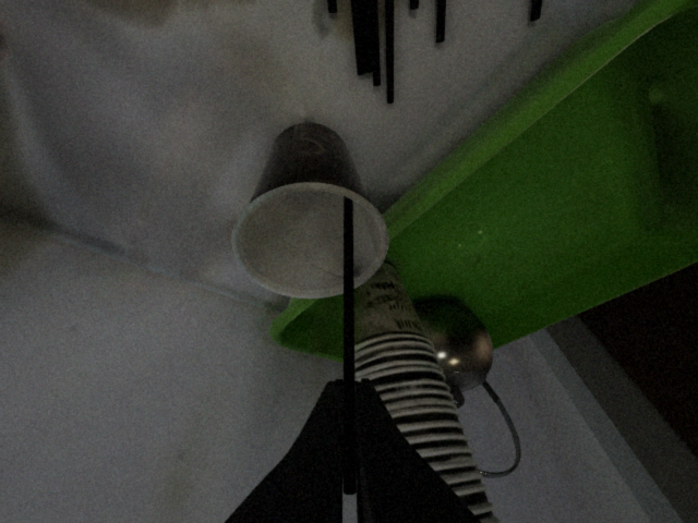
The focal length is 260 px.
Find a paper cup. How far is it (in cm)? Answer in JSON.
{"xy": [308, 199], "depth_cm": 19.0}
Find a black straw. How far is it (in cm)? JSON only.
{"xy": [441, 14], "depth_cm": 12.6}
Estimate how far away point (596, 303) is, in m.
0.286
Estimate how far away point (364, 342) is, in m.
0.187
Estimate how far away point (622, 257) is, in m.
0.280
